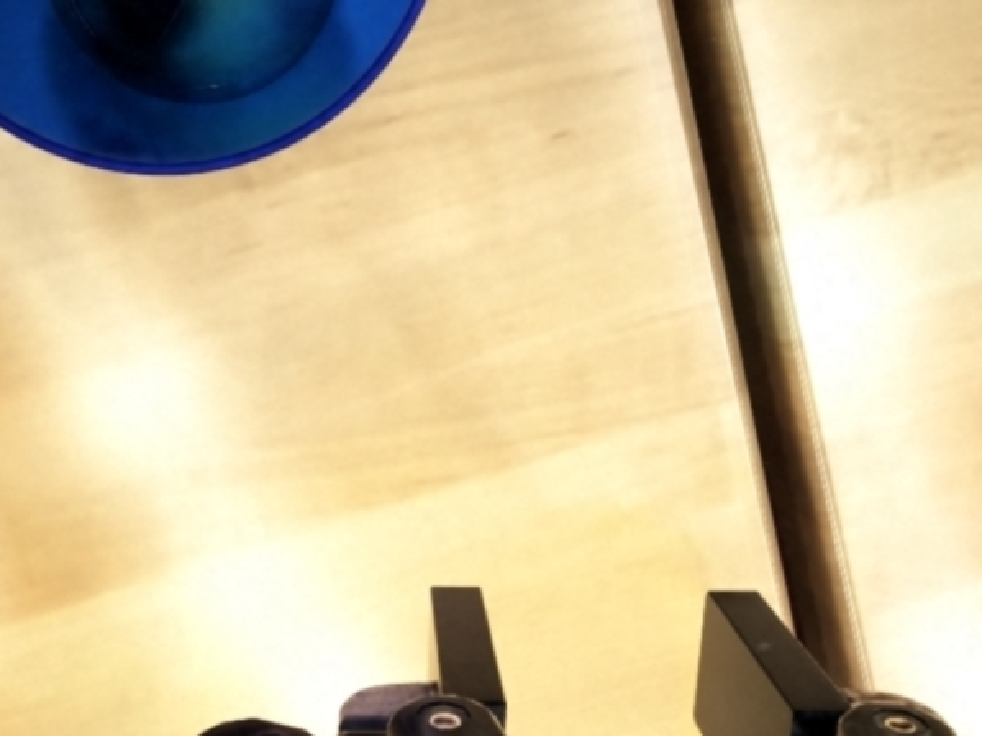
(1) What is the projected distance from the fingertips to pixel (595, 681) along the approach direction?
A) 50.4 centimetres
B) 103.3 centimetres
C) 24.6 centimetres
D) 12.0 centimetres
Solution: D
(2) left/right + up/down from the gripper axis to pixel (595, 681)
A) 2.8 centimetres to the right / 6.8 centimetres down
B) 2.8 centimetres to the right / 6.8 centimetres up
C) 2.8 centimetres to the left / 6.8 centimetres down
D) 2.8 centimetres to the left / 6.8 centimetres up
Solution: A
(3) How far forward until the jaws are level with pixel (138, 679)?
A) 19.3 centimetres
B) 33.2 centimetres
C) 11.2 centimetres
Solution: C
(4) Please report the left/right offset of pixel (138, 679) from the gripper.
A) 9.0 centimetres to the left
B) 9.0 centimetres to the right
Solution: A
